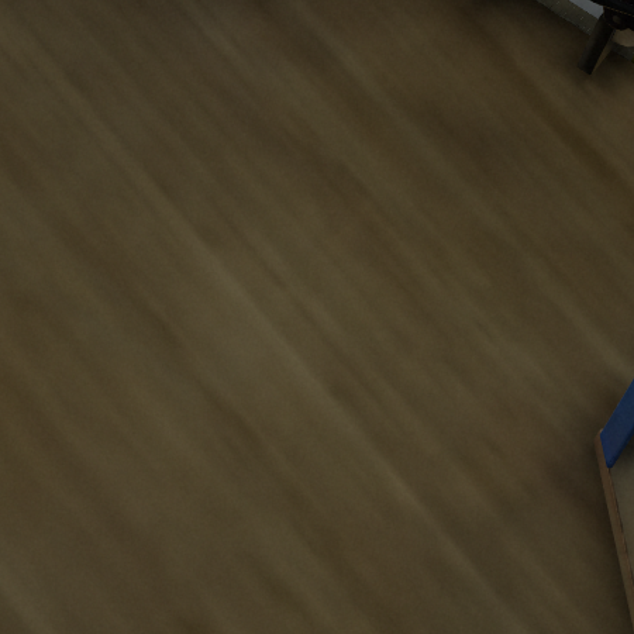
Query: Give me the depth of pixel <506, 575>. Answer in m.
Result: Approximately 0.827 m.
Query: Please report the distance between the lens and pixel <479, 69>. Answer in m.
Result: It's about 0.937 m away.
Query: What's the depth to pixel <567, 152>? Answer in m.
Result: 0.924 m, roughly.
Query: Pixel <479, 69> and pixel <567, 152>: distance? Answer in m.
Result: They're about 0.052 m apart.
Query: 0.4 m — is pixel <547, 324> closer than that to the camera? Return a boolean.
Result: False
